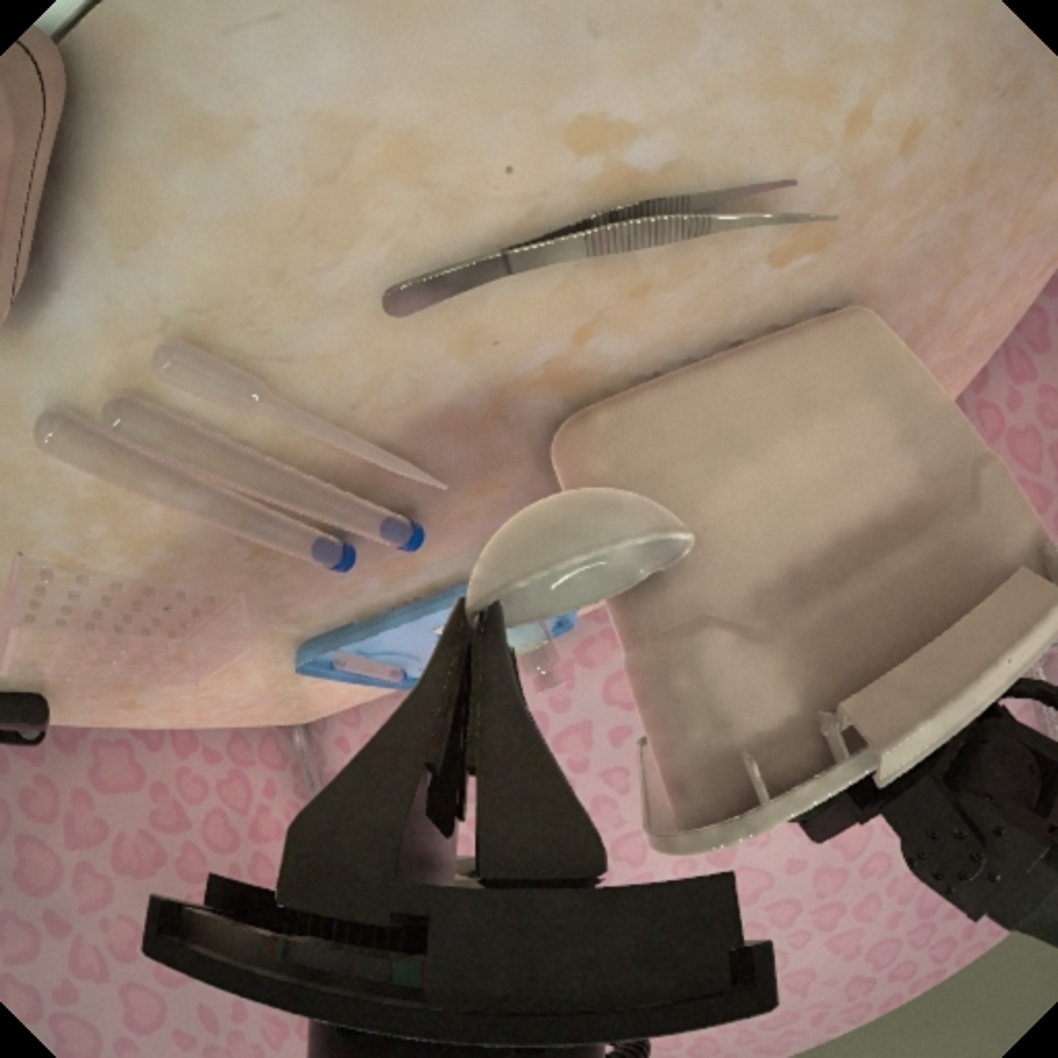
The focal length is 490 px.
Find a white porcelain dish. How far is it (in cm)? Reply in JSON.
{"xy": [637, 538], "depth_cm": 10.1}
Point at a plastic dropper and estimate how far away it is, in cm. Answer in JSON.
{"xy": [209, 377], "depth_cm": 10.2}
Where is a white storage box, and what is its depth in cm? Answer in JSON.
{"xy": [819, 639], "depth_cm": 14.0}
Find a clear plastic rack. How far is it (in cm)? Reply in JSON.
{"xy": [75, 616], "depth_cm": 17.2}
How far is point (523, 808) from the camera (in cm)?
6.8
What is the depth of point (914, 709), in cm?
10.1
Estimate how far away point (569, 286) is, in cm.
13.9
